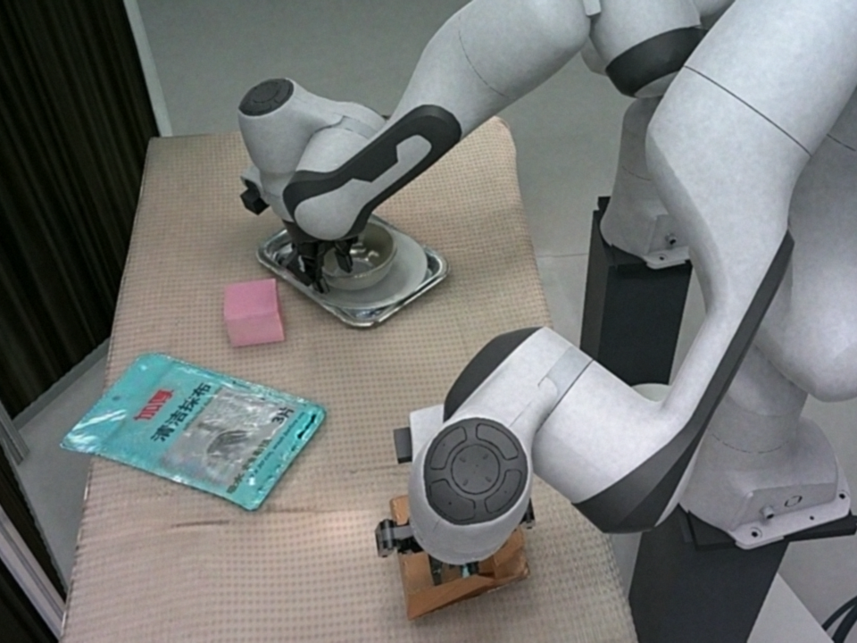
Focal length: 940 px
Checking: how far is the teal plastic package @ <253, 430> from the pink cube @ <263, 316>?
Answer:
0.6 feet
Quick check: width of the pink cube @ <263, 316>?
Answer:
0.3 feet
